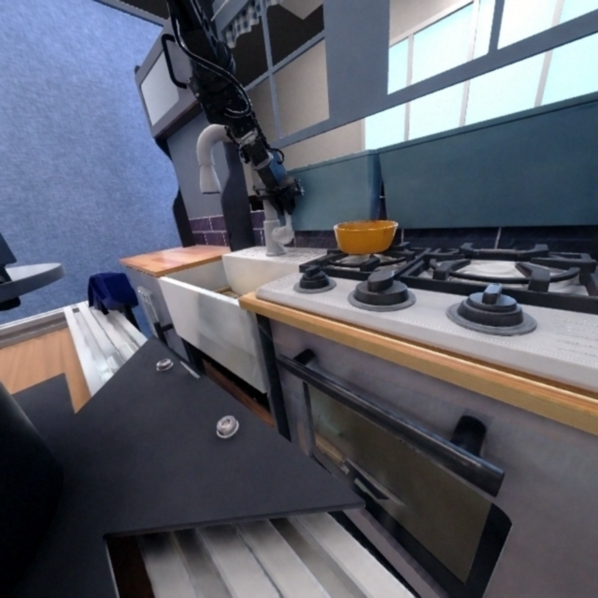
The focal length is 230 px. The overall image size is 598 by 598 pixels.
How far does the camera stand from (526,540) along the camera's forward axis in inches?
6.18

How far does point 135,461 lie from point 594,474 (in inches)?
8.33

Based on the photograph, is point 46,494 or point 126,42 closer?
point 46,494

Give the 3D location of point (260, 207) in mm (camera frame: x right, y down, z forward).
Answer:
(-138, -324, 831)

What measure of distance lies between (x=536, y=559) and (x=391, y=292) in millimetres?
200

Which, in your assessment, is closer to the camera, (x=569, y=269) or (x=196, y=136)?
(x=569, y=269)

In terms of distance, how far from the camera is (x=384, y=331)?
0.18m

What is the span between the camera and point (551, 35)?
234mm

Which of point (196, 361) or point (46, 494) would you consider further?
point (196, 361)

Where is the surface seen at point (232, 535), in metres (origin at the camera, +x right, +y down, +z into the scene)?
(-0.019, 0.066, 0.065)

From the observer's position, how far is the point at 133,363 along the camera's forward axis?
131mm

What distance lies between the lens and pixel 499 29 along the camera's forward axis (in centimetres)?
25.4

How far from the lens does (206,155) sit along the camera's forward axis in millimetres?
405

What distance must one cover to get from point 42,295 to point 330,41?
949 mm

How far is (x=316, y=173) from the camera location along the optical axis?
0.42 meters

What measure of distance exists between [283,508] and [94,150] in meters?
1.03

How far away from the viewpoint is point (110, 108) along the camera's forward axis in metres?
0.72
